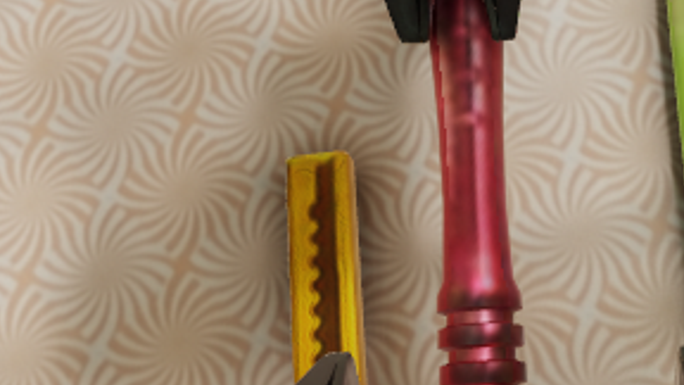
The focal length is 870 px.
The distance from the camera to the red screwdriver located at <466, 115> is 11.3 cm.
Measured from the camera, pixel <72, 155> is 21.2 cm away.
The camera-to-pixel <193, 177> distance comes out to 20.4 cm.
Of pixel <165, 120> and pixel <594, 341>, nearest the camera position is pixel <594, 341>.
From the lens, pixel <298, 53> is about 20.7 cm away.
